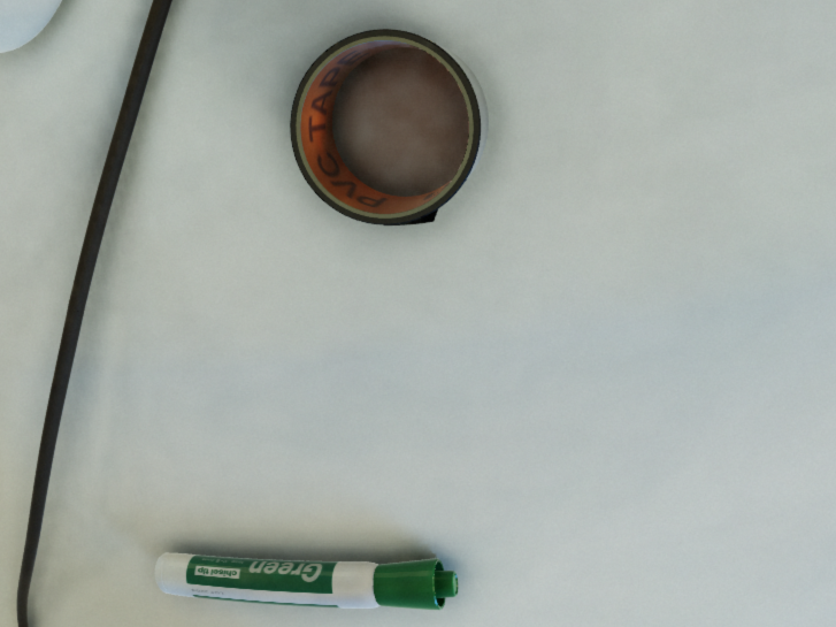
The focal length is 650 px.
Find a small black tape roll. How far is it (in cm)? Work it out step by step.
Pixel: (321, 150)
Edges: (299, 84), (473, 171)
Size in the image = √((473 − 299)² + (171 − 84)²) = 195 px
Real size ≈ 4.8 cm
Distance = focal length × real size ÷ size in the image = 650 × 4.8 ÷ 195 = 16.0 cm
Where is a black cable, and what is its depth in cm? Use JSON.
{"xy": [108, 188], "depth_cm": 18.0}
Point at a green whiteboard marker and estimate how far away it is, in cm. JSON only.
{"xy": [304, 589], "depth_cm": 19.9}
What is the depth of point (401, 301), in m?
0.192
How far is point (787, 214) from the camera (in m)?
0.181
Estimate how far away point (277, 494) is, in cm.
21.0
